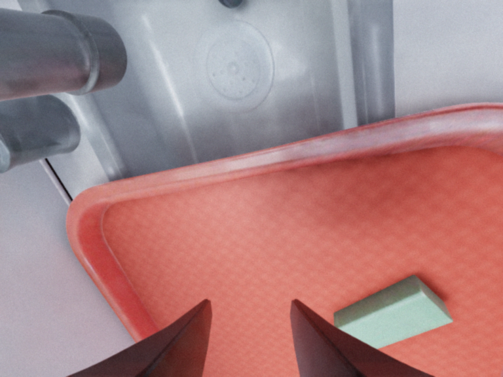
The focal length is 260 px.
- How much must you move, and which ways, to put your fingers on the spot at (279, 151)?
- 1.4 centimeters to the right, 5.7 centimeters up, 4.3 centimeters forward
- Should the TCP slide left or right to align with the green block?
- right
- What's the spacing between the jaw tips and the spot at (399, 161)?
- 9.9 centimeters
- how far left or right do the fingers have to go to be in line with the spot at (447, 203)
- 10.0 centimeters to the right
- vertical distance from gripper axis to the green block (gripper frame)?
- 4.3 centimeters down
- Seen from my wrist camera, is the spot at (447, 203) above or below my line, and how far?
- 3.1 centimeters up
